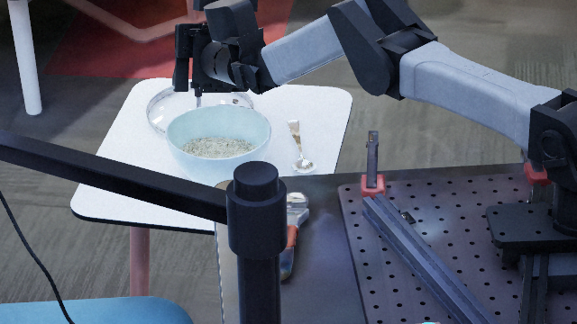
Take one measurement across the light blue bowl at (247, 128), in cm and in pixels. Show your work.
Real size ≈ 15.2 cm
Opposite edges: (174, 159), (268, 120)
Size in the image = sqrt((268 - 174)^2 + (159 - 120)^2) = 102 px
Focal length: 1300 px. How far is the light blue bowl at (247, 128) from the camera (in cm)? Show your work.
Distance = focal length * real size / size in the image = 1300 * 15.2 / 102 = 193.7 cm
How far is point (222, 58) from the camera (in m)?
1.822
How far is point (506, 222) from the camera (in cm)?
144.5
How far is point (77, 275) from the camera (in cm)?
270.4
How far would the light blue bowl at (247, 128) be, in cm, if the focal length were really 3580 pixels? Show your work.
Distance = focal length * real size / size in the image = 3580 * 15.2 / 102 = 533.5 cm
